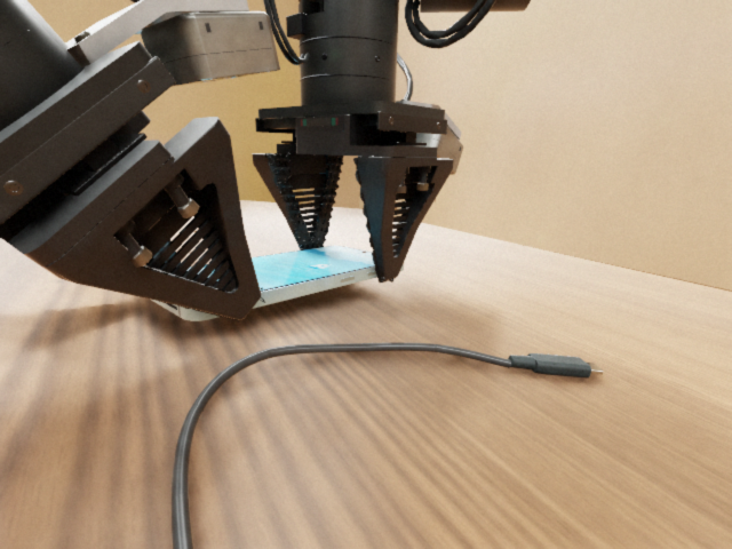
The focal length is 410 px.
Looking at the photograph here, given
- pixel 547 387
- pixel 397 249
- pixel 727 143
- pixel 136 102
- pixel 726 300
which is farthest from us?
pixel 727 143

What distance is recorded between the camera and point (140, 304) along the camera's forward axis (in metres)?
0.209

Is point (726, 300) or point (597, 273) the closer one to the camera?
point (726, 300)

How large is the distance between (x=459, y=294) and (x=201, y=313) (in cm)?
19.4

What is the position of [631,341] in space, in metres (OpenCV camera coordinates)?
(0.158, 0.040, 0.241)

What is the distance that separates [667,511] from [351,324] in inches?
5.68

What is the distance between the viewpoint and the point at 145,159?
11.6cm

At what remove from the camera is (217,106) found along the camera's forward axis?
89.2 cm

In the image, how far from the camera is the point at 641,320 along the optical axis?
29.0cm

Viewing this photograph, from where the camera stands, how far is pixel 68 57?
0.131m

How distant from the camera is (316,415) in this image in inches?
5.10

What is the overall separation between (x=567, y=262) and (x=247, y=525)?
55.0cm

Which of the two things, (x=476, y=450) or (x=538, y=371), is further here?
(x=538, y=371)

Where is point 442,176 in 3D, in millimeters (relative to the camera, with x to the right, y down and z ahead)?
(45, -58, 240)

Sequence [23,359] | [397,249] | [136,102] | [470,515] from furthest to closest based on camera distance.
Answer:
[397,249], [23,359], [136,102], [470,515]

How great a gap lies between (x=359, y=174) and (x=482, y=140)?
0.626 metres

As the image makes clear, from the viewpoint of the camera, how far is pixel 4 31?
0.373ft

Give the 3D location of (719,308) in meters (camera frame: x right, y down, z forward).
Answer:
(0.317, 0.030, 0.364)

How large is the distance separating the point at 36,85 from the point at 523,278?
0.379 metres

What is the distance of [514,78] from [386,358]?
687 mm

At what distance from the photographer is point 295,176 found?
0.911 feet

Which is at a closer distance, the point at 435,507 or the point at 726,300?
the point at 435,507

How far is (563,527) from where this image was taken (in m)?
0.096
